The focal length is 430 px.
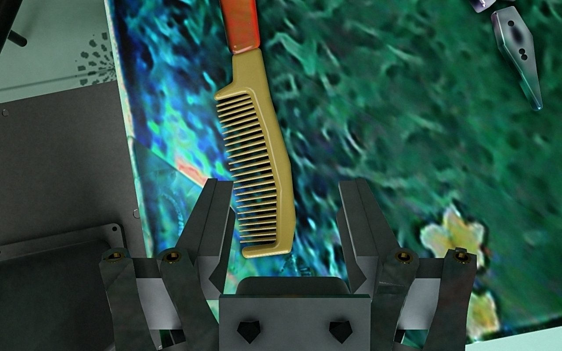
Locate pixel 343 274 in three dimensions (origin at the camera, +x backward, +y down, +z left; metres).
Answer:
(-0.268, 0.062, -0.039)

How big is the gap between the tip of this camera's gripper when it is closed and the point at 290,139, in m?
0.071

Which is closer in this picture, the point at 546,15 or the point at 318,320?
the point at 318,320

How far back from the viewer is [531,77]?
10.41 inches

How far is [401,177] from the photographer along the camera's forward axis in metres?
0.271

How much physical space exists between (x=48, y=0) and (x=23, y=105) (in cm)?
57.6

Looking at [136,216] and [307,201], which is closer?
[307,201]

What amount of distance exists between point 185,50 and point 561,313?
0.936 ft

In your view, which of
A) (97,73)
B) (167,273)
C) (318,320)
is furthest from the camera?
(97,73)

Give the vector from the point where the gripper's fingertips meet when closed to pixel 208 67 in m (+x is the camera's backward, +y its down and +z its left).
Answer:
(-0.066, -0.079, 0.049)

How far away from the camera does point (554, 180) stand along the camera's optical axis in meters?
0.271

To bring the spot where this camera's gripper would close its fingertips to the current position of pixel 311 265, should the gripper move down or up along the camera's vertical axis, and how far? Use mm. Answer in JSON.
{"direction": "down", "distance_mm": 45}

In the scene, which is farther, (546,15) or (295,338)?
(546,15)

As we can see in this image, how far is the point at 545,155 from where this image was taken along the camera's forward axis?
0.891ft

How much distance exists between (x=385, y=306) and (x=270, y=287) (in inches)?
2.05

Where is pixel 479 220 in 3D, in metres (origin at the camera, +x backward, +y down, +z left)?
(-0.270, 0.028, -0.123)

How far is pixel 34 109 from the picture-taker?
60.4 centimetres

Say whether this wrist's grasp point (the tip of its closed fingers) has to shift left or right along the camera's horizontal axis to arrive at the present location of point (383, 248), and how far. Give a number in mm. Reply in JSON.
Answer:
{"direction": "right", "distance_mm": 34}

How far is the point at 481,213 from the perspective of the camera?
27.0 cm

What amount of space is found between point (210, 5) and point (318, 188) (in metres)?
0.136

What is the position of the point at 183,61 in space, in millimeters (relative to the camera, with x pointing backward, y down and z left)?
(-276, -72, 62)

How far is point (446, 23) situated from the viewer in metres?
0.276

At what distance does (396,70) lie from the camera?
275 mm

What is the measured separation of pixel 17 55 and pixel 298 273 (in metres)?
1.053

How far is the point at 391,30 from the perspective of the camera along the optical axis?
0.276m

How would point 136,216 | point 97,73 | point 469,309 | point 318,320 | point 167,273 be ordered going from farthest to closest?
point 97,73 → point 136,216 → point 469,309 → point 167,273 → point 318,320

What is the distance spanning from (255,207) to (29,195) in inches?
18.32
